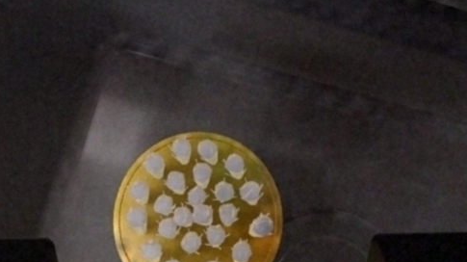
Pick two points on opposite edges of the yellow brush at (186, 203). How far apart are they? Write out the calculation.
Physical size ≈ 3.9 cm
Edges: (115, 203), (281, 203)
Size in the image = 281 - 115 = 166 px
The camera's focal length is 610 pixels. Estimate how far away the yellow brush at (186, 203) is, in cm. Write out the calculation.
Distance from the camera = focal length · physical size / size in the image = 610 · 3.9 / 166 = 14.3 cm
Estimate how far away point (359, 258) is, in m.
0.20
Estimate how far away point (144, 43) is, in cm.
21.2
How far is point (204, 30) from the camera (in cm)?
18.5
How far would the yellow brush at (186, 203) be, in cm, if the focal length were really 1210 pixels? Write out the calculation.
Distance from the camera = focal length · physical size / size in the image = 1210 · 3.9 / 166 = 28.4 cm
